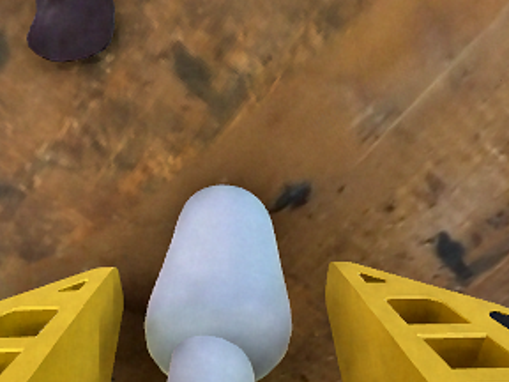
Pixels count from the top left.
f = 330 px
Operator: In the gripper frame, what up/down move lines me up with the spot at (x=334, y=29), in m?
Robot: 0.060 m up
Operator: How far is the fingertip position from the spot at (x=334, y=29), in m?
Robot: 0.072 m
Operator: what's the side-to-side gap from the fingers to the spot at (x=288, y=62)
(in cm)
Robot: 1.8 cm to the right
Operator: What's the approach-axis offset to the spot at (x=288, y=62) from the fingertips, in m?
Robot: 0.027 m
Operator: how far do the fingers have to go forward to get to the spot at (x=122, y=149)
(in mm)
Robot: 24 mm
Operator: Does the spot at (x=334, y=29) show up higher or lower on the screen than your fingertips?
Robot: higher
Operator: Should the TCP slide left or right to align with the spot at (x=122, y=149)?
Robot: left
